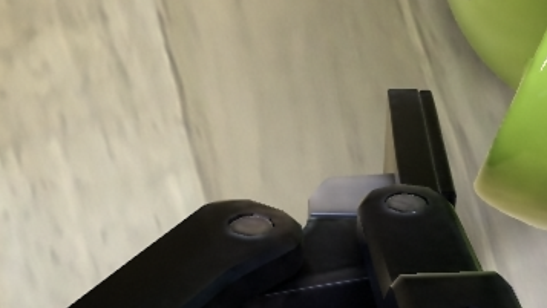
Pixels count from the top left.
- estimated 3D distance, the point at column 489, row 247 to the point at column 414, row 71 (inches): 1.6
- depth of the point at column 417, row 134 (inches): 6.0
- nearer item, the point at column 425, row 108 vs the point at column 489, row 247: point at column 425, row 108
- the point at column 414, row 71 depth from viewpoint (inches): 9.0
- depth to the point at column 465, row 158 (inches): 8.8
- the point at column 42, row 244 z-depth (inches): 8.8
